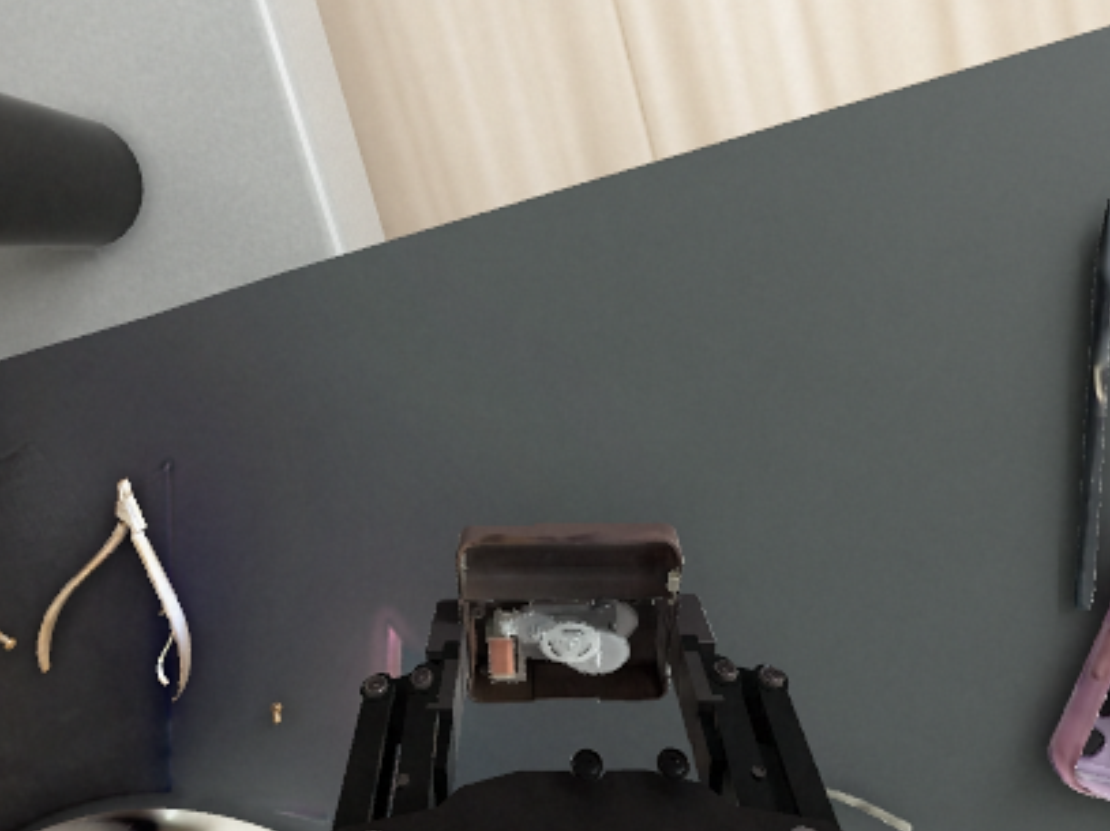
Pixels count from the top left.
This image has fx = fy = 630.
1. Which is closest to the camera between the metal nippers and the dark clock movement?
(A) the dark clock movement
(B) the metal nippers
A
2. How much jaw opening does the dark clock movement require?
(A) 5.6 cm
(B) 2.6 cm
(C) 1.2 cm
A
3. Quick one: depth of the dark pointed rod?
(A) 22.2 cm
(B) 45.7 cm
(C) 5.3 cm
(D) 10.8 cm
A
